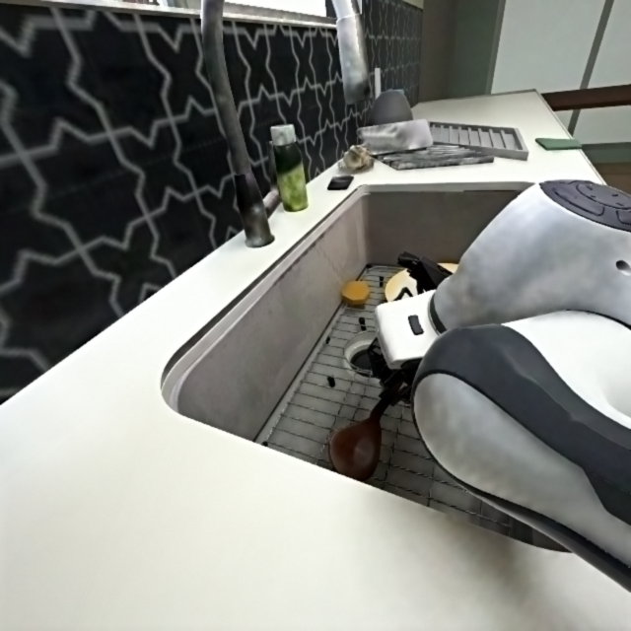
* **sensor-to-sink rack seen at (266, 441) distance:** 20.4 in
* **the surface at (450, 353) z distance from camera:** 7.0 in
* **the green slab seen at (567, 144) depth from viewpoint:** 33.5 in
